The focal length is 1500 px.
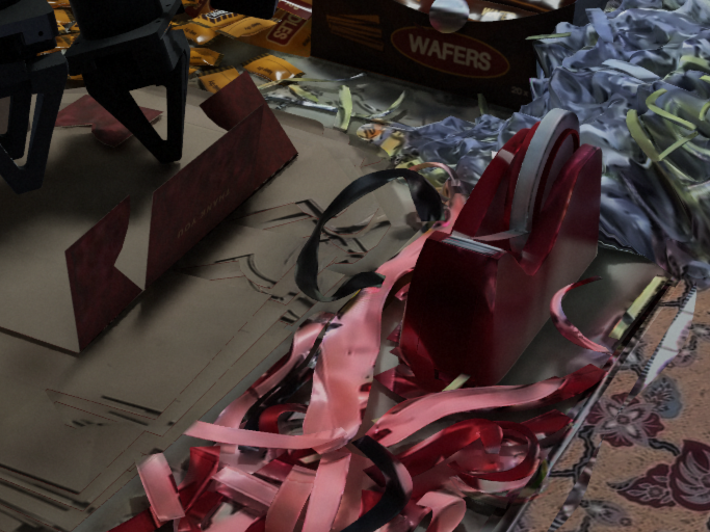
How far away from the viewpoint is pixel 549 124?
0.91 meters

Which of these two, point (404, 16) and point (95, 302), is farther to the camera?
point (404, 16)

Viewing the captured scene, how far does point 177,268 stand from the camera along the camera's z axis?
0.94 meters

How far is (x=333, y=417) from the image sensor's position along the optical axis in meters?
0.78

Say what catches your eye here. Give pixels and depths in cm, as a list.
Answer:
- black ribbon (432,205): 97.9 cm

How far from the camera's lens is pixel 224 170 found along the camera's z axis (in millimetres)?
953

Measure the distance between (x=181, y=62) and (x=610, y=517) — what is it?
0.43 metres

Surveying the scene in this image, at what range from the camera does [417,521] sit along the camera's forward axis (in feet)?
2.50

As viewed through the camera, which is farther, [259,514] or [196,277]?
[196,277]

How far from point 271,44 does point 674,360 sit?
50.1 centimetres

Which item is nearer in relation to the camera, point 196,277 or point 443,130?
point 196,277

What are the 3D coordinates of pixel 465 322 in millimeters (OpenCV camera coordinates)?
(62, 32, 845)

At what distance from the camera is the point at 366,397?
2.615 feet

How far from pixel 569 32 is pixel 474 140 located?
105mm

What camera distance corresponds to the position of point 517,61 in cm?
114.5

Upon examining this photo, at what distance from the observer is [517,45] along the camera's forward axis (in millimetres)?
1139

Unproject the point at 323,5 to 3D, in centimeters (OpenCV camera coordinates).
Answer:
(-2.5, -20.9, 120.2)

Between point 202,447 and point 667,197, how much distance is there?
0.38 m
